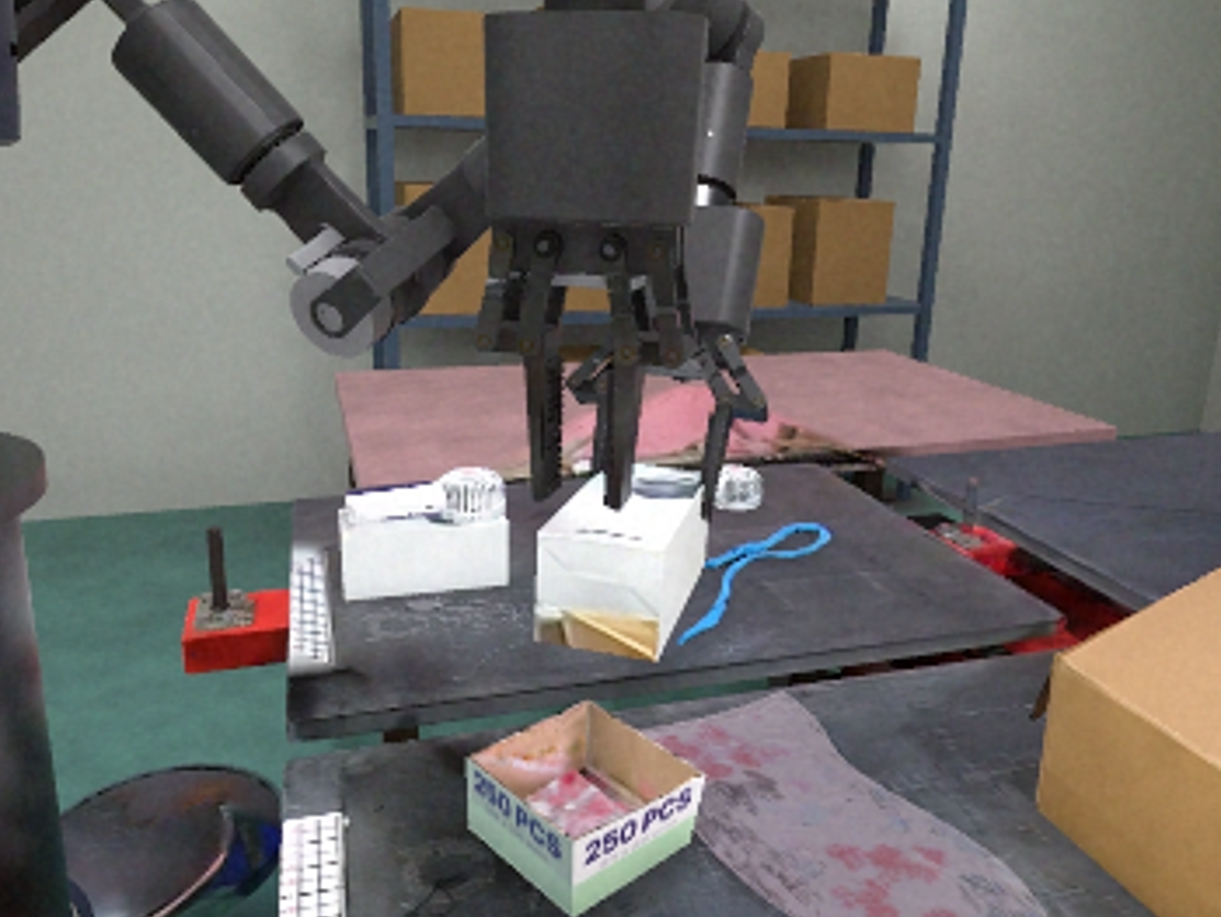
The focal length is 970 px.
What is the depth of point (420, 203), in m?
0.813
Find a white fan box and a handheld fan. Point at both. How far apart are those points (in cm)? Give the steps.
White fan box: at (479, 556), depth ≈ 85.8 cm
Handheld fan: at (486, 489), depth ≈ 85.4 cm
Offset across the image ≈ 5.9 cm
Depth offset = 85.8 - 85.4 = 0.4 cm
Straight-line distance = √(offset across the image² + depth offset²) = √(5.9² + 0.4²) = 5.9 cm
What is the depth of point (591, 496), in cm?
55.2
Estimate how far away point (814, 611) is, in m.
0.839
